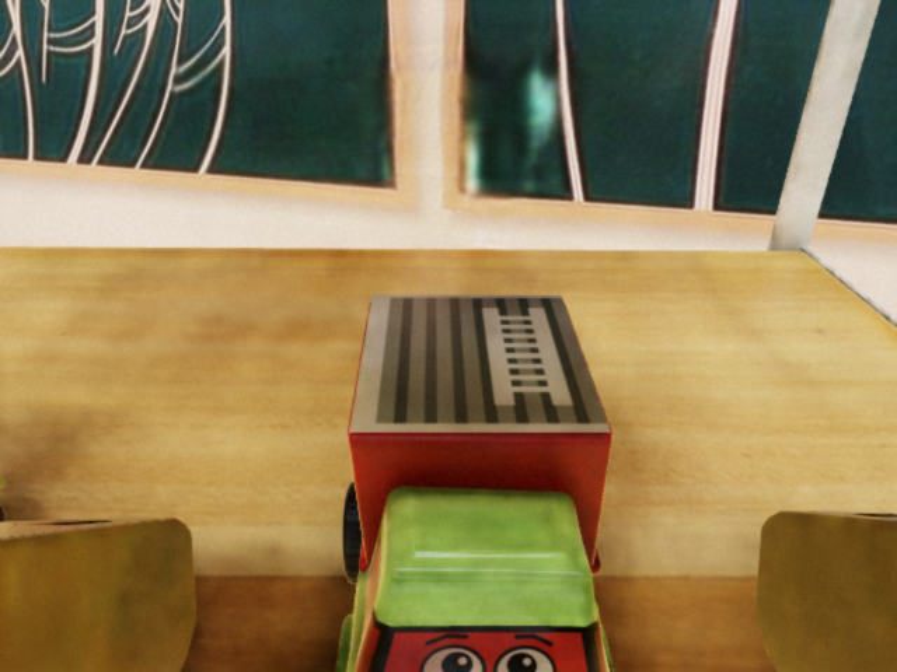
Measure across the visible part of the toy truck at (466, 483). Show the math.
True size ~ 2.6 cm
Edges: (350, 483), (605, 483)
Size in pixels = 605 - 350 = 255 px
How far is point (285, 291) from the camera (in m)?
0.166
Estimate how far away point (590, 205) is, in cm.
38.2
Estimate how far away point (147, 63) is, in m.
0.389
